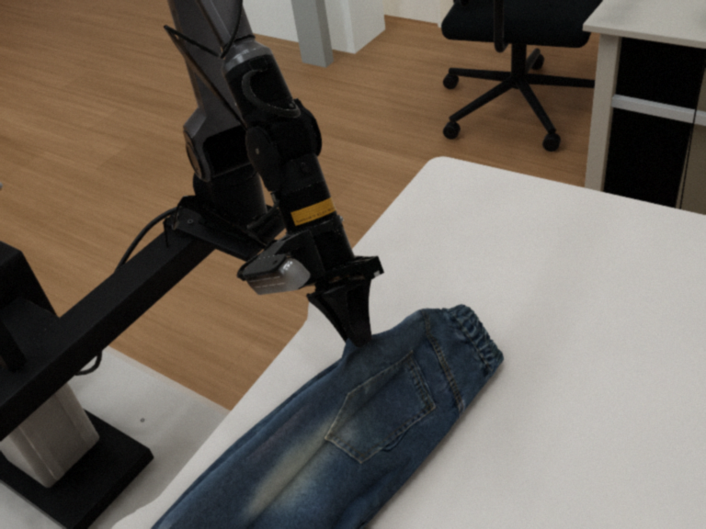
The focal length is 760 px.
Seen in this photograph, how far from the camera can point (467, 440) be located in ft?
2.99

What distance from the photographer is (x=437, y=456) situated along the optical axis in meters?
0.90

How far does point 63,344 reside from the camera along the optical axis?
987 mm

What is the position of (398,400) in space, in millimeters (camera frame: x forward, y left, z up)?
(878, -53, -158)

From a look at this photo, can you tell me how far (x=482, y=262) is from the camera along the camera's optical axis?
3.741 feet

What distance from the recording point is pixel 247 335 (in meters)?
2.11

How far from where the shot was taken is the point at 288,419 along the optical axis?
764mm

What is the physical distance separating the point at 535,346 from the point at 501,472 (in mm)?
199

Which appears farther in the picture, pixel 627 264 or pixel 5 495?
pixel 5 495

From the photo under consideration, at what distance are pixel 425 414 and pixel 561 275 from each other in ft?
1.12

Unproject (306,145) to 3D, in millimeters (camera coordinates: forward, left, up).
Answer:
(780, 48, 122)

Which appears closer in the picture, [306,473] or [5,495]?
[306,473]

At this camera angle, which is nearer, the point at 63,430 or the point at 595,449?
the point at 595,449

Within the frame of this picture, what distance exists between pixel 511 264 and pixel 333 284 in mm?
397

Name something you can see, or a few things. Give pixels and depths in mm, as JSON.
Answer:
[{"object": "blue denim pants", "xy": [351, 472], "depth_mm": 835}, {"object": "chair", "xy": [472, 19], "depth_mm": 2414}]

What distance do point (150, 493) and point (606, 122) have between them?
1536 millimetres

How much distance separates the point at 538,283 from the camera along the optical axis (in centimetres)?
109.3

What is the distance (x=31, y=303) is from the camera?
105.9cm
